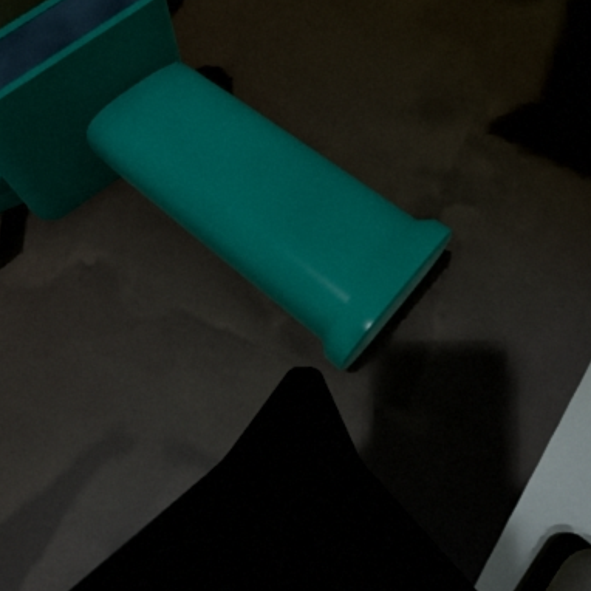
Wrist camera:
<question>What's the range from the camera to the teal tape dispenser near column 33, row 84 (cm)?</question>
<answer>20.3</answer>
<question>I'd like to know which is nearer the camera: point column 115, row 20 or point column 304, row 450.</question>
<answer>point column 304, row 450</answer>
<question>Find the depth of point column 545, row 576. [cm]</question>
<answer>84.9</answer>
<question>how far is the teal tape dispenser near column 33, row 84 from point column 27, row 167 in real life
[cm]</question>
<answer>3.4</answer>
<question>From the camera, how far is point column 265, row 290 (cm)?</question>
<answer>22.9</answer>
